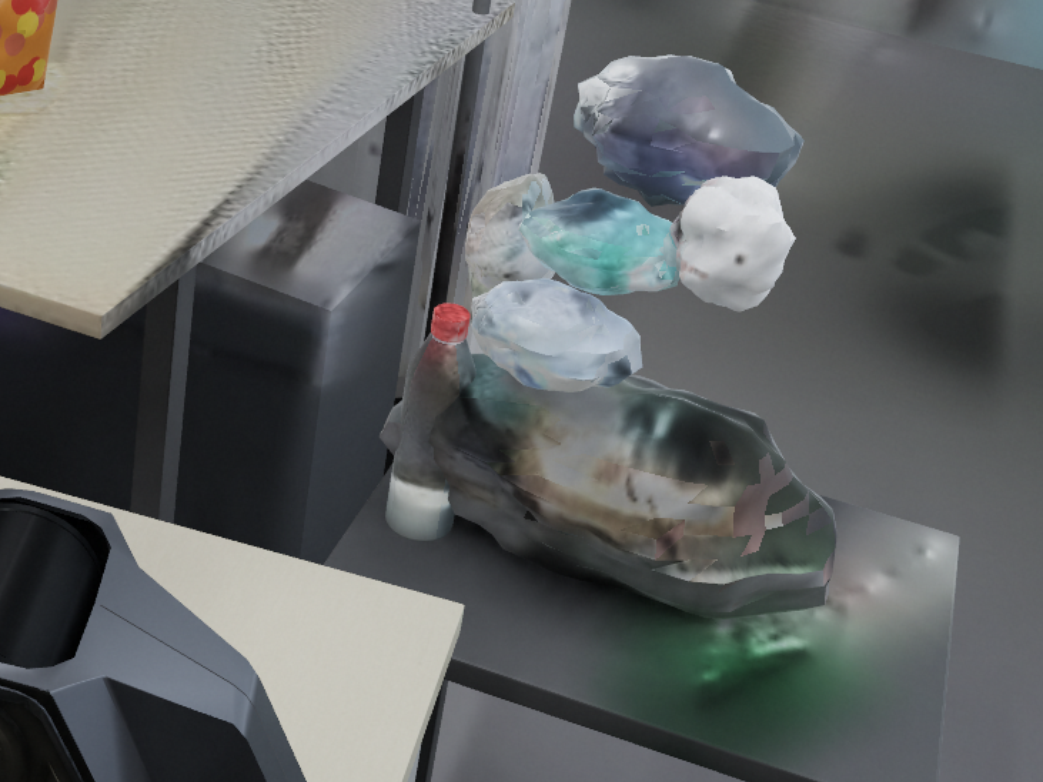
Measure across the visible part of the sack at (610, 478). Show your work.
Actual size ~ 36.0 cm
Endpoints: (433, 426), (836, 545)
Apparent size = sqrt((836 - 433)**2 + (545 - 426)**2) = 420 px
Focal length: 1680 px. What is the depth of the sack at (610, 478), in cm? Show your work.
Distance from the camera = focal length * actual size / apparent size = 1680 * 36.0 / 420 = 144.0 cm
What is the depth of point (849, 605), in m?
1.517
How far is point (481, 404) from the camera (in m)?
1.441
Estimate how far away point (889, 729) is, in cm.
137.4
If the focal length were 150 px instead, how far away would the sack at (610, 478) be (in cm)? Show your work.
Distance from the camera = focal length * actual size / apparent size = 150 * 36.0 / 420 = 12.9 cm
